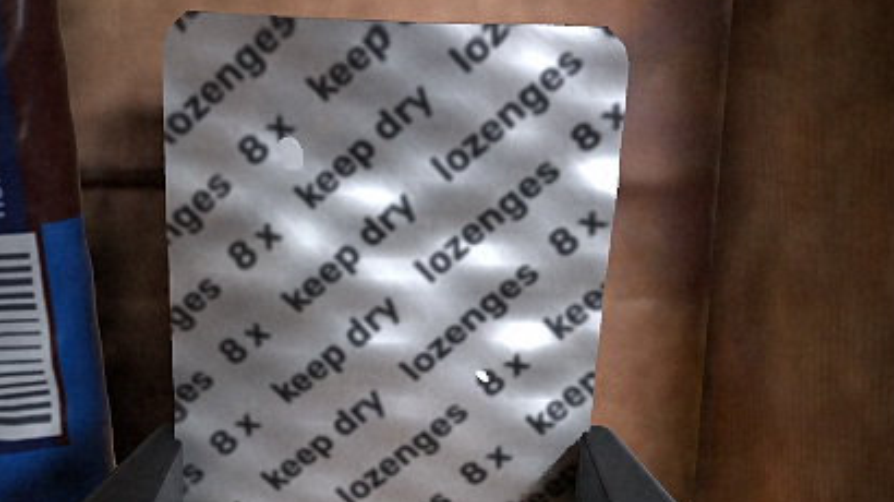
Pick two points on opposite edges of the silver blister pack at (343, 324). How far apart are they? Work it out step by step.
Physical size ≈ 3.8 cm
Edges: (170, 324), (599, 324)
Size in the image = 599 - 170 = 429 px
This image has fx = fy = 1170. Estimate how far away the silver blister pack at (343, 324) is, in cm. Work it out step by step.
Distance from the camera = focal length × physical size / size in the image = 1170 × 3.8 / 429 = 10.4 cm
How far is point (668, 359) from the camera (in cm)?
17.5
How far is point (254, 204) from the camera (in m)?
0.099
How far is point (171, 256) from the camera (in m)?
0.101
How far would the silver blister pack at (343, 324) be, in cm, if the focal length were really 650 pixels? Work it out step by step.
Distance from the camera = focal length × physical size / size in the image = 650 × 3.8 / 429 = 5.8 cm
